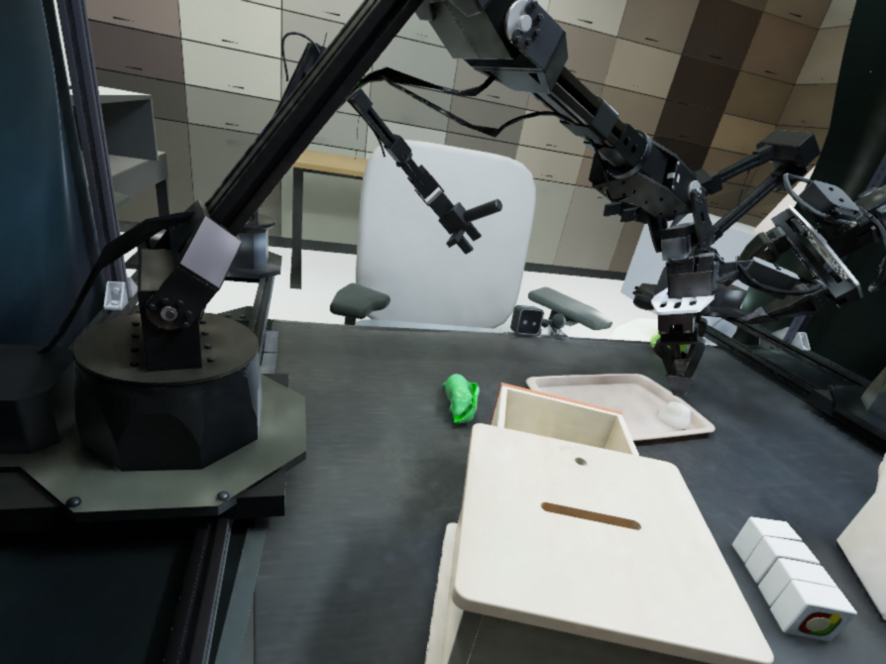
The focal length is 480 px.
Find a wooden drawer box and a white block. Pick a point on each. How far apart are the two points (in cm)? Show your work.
Wooden drawer box: pixel (556, 587), depth ≈ 23.2 cm
White block: pixel (762, 567), depth ≈ 40.1 cm
Difference in the image plane ≈ 22.1 cm
Depth difference = 40.1 − 23.2 = 16.9 cm
Distance = √(difference in the image plane² + depth difference²) = √(22.1² + 16.9²) = 27.8 cm
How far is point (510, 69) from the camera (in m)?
0.37
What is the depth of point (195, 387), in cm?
33.2
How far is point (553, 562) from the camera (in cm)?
24.6
